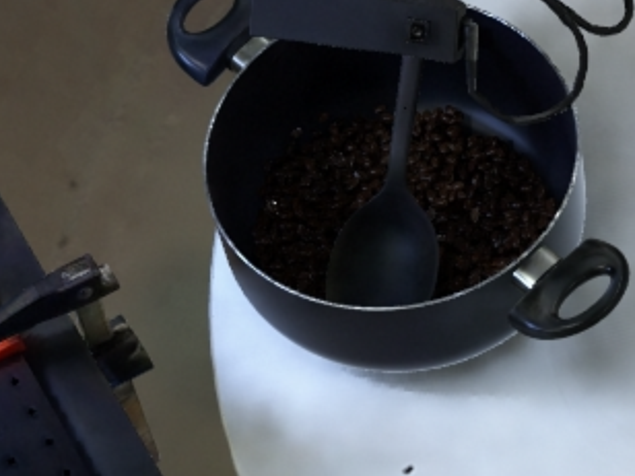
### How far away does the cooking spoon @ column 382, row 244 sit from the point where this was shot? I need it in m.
2.73 m

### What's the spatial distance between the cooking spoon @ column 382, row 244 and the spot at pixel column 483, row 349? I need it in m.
0.11 m

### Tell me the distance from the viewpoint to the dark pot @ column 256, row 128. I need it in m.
2.76 m

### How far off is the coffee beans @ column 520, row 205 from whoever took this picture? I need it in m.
2.74 m

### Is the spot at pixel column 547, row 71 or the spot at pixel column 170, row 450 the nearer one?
the spot at pixel column 547, row 71

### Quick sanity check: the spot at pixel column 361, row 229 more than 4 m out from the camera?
nope

